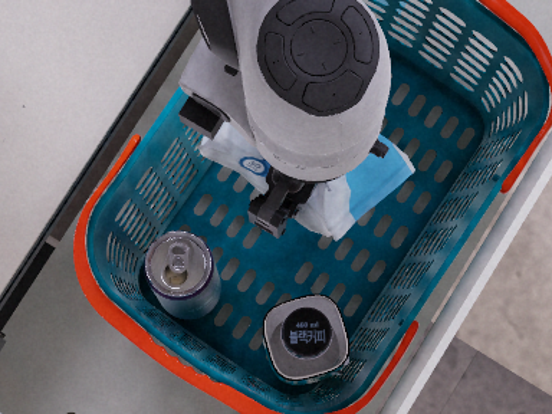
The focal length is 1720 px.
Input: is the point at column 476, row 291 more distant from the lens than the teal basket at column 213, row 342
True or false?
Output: false
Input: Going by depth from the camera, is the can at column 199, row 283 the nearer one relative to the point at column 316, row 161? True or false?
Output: false
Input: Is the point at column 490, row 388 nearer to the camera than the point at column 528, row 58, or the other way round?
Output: the point at column 528, row 58
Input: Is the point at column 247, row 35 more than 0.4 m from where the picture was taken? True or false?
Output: true
